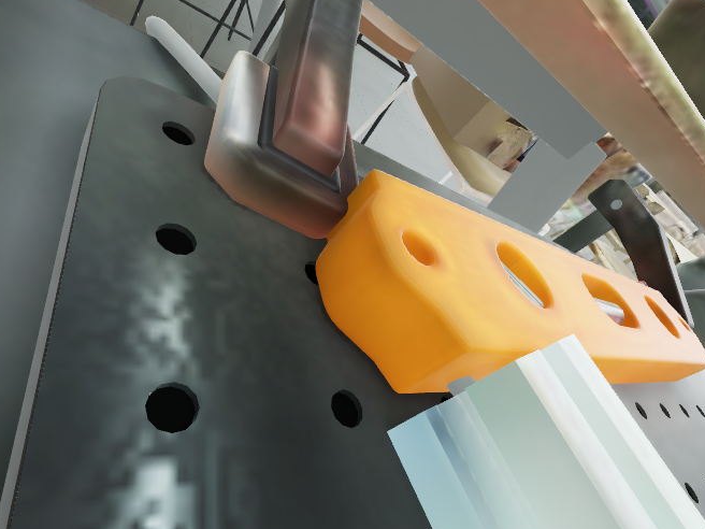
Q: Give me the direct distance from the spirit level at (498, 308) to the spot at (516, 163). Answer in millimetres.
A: Around 1064 millimeters.
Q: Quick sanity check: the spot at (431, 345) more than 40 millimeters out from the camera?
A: Yes.
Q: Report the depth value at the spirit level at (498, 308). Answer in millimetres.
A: Around 75 millimeters.
